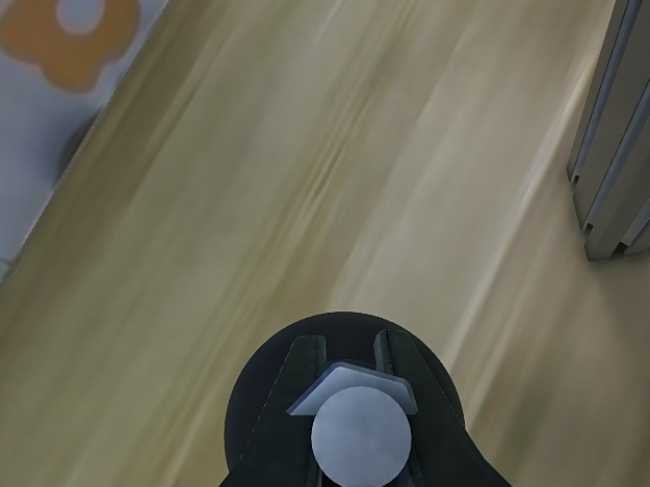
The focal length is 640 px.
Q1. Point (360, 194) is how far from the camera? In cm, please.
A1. Maybe 39.0 cm.

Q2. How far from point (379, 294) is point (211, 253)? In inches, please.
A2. Around 4.4 in.

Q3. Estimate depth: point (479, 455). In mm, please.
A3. The camera is 72 mm from point (479, 455).

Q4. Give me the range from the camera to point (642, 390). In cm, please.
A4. The camera is 32.4 cm from point (642, 390).

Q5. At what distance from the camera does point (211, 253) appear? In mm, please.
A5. 403 mm or so.

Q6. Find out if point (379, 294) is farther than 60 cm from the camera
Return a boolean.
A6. false

